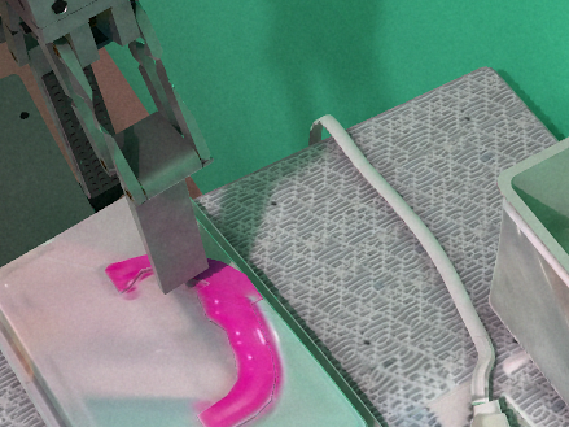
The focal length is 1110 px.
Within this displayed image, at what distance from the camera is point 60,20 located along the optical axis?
0.339 meters

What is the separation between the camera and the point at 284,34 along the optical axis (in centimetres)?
90.3

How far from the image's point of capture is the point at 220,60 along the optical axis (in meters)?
1.098

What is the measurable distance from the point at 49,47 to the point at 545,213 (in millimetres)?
219

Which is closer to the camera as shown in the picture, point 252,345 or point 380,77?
point 252,345

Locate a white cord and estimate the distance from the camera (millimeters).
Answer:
(473, 330), 488 millimeters

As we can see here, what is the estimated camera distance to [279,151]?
1059 millimetres

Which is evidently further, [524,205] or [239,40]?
[239,40]

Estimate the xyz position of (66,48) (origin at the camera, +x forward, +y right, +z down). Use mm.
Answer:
(352, -69, -52)

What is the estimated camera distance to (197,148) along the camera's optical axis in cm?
37.9

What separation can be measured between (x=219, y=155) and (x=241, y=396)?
834mm

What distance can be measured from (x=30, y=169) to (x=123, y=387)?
0.666m

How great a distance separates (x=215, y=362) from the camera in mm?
464

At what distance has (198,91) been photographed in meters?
1.229

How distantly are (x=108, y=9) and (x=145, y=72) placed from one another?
0.118 ft

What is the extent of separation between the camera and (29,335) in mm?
476

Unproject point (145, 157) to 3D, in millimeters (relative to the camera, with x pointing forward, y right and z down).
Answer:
(381, -47, -19)
